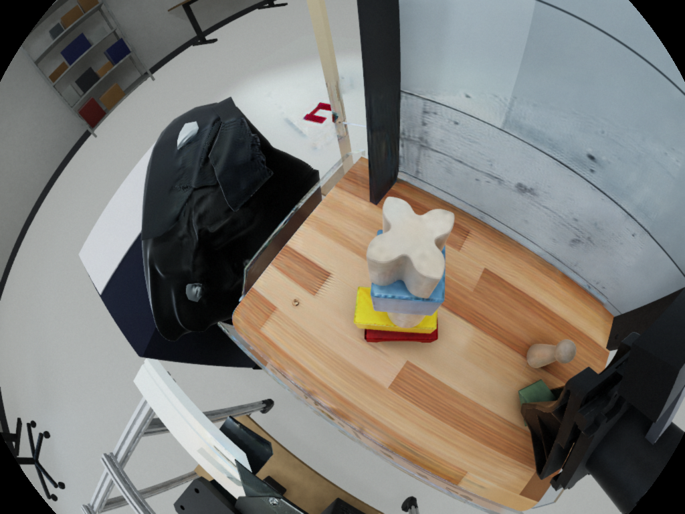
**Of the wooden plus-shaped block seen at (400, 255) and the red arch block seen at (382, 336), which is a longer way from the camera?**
The red arch block.

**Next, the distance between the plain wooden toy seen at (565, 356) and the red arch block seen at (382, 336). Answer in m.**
0.157 m.

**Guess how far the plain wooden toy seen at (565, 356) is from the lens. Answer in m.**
0.147 m.

